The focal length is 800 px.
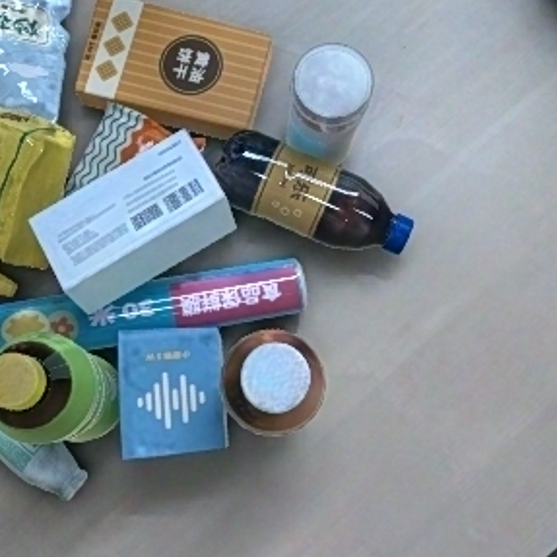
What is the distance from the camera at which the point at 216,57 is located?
24.69 inches

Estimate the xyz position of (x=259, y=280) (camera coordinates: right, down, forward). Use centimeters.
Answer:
(-1.5, 0.2, 58.6)

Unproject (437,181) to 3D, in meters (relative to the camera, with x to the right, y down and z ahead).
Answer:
(0.127, -0.077, 0.650)

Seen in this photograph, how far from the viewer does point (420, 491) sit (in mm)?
605

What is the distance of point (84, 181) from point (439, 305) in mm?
293

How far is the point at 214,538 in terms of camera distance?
0.59 m

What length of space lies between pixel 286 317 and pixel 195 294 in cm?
8.2

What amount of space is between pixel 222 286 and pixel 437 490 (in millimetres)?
223

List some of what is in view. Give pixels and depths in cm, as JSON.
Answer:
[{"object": "white box", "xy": [156, 198], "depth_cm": 53.7}, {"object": "dark cola bottle", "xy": [340, 202], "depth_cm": 58.3}]

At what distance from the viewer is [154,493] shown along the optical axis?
59.7cm

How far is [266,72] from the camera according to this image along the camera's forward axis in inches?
25.78

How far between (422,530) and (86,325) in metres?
0.29

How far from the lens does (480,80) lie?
66.7 centimetres

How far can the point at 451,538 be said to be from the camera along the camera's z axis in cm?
60.0

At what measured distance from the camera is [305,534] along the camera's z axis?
596mm
